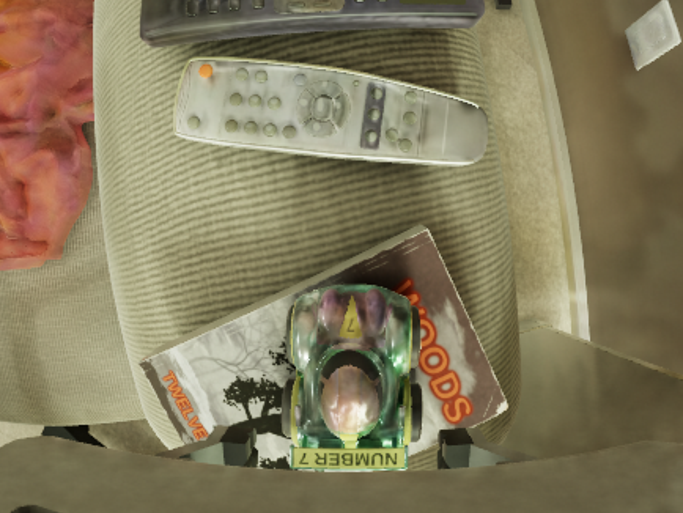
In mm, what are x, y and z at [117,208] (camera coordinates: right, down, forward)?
(-158, -31, 307)

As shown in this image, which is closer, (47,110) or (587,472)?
(587,472)

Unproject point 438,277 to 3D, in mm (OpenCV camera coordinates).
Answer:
(47, 11, 228)

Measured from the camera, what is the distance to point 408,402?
0.203 metres

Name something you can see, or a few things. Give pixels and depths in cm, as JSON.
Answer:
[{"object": "small green car", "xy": [339, 387], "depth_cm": 18.4}]

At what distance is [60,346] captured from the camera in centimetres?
53.2

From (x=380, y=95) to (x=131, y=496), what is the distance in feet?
0.670

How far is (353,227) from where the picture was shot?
0.255m

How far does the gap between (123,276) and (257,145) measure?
0.161 metres

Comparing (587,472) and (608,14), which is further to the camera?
(608,14)

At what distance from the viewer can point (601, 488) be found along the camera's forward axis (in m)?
0.093

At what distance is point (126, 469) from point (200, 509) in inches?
1.08

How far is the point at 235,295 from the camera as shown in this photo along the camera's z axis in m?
0.268

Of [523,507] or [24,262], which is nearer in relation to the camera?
[523,507]

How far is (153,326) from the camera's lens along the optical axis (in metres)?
0.301

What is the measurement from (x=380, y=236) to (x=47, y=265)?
0.484m

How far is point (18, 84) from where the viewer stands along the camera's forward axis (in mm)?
442

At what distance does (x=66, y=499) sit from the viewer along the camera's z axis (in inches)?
3.48
